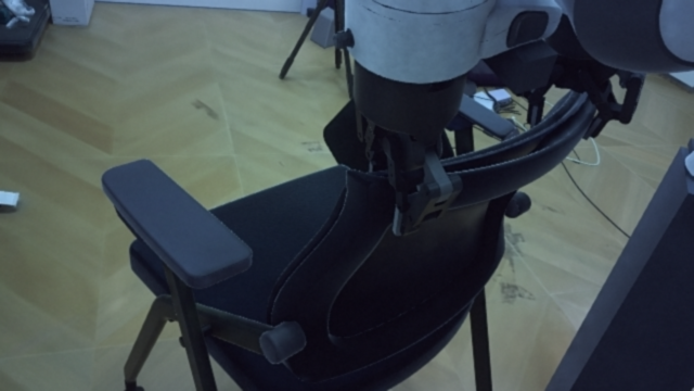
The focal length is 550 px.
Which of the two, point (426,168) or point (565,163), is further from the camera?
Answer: point (565,163)
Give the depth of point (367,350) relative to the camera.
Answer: 649 millimeters
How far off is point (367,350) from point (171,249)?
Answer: 257 millimeters
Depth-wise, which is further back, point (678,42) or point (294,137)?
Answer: point (294,137)
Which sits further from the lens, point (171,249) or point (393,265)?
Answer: point (393,265)
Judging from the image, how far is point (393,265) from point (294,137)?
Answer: 1545 millimeters
